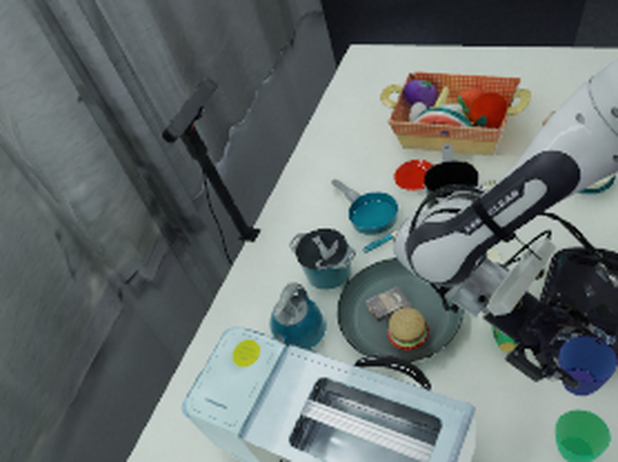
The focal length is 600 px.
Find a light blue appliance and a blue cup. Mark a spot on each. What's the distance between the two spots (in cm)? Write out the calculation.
Light blue appliance: pixel (274, 380), depth ≈ 101.2 cm
Blue cup: pixel (583, 356), depth ≈ 95.5 cm
Gap across the image ≈ 48.8 cm
Depth gap = 101.2 - 95.5 = 5.7 cm
Distance = sqrt(gap across the image^2 + depth gap^2) = sqrt(48.8^2 + 5.7^2) = 49.1 cm
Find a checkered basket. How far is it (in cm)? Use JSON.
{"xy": [416, 138], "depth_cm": 144.5}
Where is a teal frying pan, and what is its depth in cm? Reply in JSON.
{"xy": [370, 212], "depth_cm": 141.9}
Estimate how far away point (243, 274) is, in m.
1.427
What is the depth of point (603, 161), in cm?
69.2
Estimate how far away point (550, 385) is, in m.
1.077
